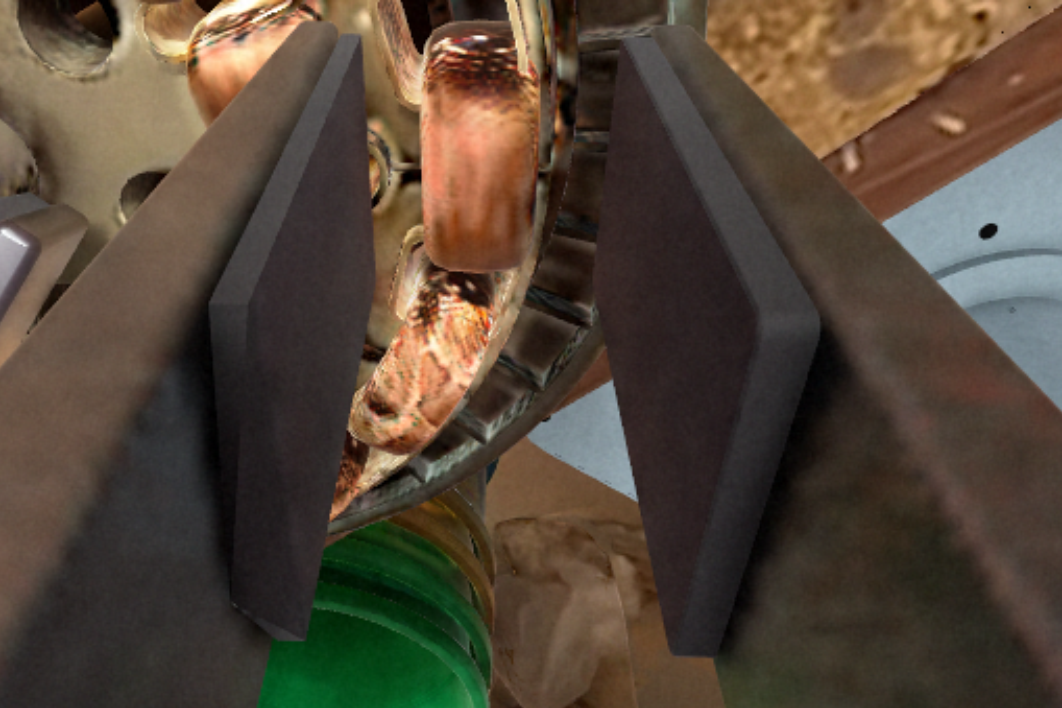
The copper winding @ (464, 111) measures 0.5 in across.
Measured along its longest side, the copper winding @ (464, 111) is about 1.1 in.
